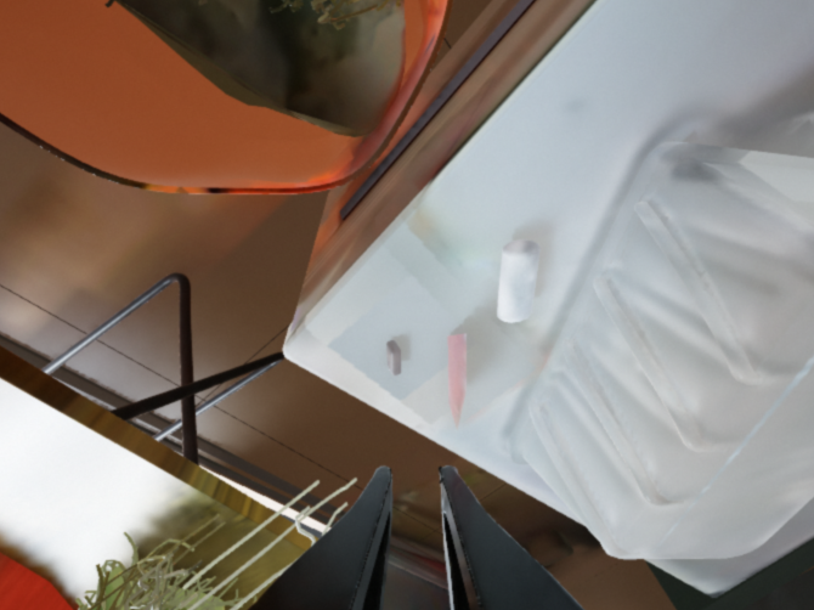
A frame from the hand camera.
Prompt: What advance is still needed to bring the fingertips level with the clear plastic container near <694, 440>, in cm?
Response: 1.2 centimeters

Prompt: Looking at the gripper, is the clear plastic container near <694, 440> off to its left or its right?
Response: Right

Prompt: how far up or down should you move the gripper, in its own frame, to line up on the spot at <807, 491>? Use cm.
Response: Down: 3.8 centimeters

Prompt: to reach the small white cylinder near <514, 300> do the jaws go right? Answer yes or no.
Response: Yes

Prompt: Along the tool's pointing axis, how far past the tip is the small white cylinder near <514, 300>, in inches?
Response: 2.6 inches

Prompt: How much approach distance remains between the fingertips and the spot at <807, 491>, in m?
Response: 0.036 meters

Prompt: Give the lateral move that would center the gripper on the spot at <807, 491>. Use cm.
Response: Right: 19.4 centimeters

